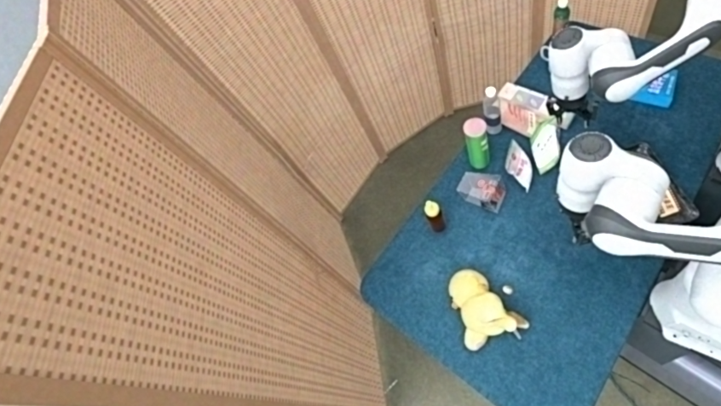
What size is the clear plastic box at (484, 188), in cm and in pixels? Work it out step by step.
Physical size ~ 15.0 cm
Opposite edges: (462, 179), (503, 196)
Size in the image = sqrt((503 - 462)**2 + (196 - 179)**2) = 44 px
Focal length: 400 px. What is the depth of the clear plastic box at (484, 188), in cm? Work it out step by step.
Distance = focal length * physical size / size in the image = 400 * 15.0 / 44 = 136.4 cm
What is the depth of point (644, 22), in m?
1.781
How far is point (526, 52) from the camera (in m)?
2.223
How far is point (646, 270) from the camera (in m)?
1.130
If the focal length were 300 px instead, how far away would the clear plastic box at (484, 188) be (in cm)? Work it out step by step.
Distance = focal length * physical size / size in the image = 300 * 15.0 / 44 = 102.3 cm
